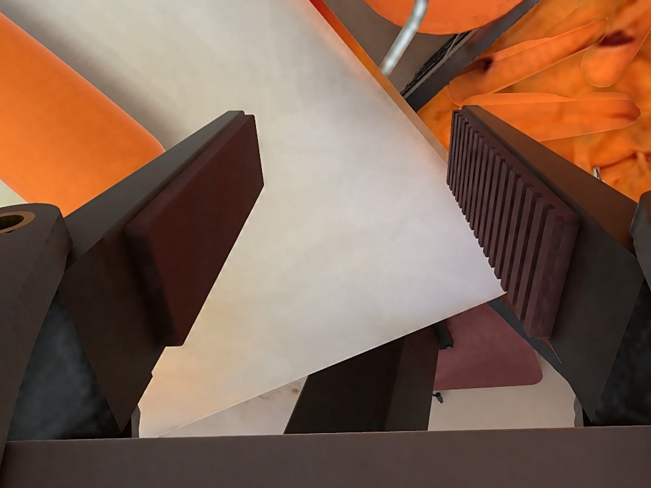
Along the camera's viewing axis, the carrot seen at 528,63 is 12.5 inches out.
Seen from the camera, point 371,106 lies at a depth of 6.3 inches.
Checking point 164,305 against point 229,272, the farther from the camera turns out to be point 229,272.
Along the optical axis, point 225,55 is offset behind point 351,473 by 5.5 inches.
Point 460,258 lies at roughly 7.7 inches from the camera.
Point 225,55 and point 377,299 are 5.4 inches apart.
